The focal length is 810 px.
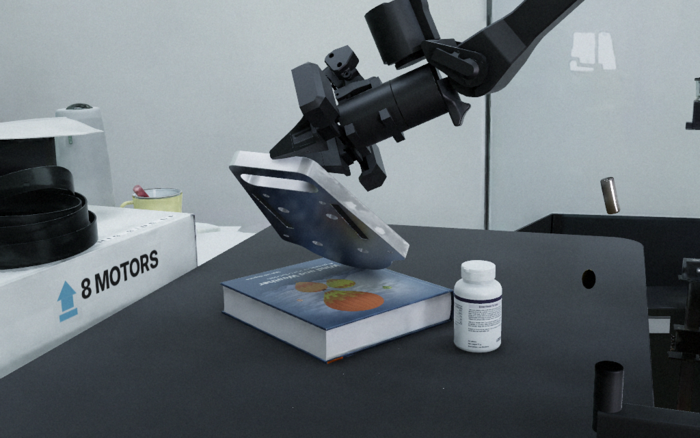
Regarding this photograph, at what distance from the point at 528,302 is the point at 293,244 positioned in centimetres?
48.3

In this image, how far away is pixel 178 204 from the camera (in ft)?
5.126

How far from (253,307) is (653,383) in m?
1.360

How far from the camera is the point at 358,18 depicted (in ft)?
7.264

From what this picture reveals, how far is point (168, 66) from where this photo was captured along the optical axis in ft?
7.604

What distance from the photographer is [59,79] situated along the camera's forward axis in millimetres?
2371

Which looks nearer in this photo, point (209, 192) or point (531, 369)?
point (531, 369)

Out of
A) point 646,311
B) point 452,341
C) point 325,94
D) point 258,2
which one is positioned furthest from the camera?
point 258,2

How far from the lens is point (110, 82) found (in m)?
2.352

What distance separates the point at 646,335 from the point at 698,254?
4.184ft

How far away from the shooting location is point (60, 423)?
2.631 feet

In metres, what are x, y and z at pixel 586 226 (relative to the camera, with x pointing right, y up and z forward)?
(0.635, -0.021, 2.173)

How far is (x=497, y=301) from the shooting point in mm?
941

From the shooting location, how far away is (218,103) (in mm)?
2323

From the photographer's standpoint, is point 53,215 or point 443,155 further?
point 443,155

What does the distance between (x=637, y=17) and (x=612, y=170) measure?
0.407m

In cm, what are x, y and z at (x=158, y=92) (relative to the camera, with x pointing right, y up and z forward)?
(-55.2, 36.6, 233.9)
